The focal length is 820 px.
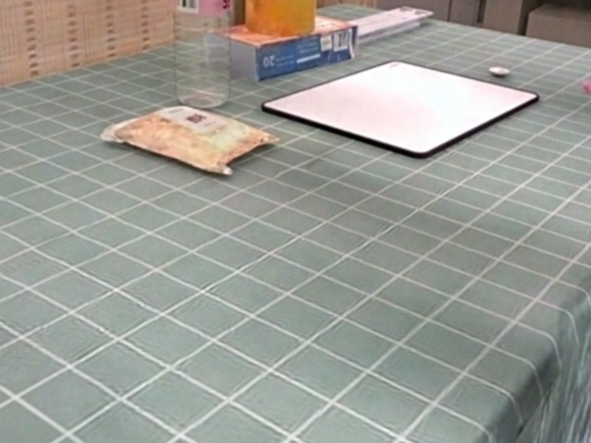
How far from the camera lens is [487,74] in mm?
1148

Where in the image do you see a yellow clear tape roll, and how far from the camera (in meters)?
(267, 5), 1.067 meters

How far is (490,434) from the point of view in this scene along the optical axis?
46.5cm

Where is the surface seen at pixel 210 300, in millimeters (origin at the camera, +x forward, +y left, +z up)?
(576, 59, -55)

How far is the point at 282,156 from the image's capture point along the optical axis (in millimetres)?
827

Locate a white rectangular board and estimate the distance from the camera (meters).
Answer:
(423, 98), 1.007 meters

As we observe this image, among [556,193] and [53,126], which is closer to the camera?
[556,193]

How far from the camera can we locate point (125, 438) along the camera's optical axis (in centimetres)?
44.5

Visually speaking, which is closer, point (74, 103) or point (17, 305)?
point (17, 305)

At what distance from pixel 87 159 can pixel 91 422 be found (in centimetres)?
39.1

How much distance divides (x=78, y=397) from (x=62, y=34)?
2.308ft

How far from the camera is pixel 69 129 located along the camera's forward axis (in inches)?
34.19

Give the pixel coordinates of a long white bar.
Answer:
(394, 26)

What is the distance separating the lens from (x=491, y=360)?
52.4cm

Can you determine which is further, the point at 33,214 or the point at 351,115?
the point at 351,115

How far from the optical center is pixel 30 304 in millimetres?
561

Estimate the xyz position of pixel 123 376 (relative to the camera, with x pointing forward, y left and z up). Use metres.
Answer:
(0.493, 0.103, -0.093)

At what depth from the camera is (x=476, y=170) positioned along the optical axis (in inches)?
32.23

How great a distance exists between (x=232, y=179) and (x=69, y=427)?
1.179ft

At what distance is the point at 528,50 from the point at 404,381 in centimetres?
91.8
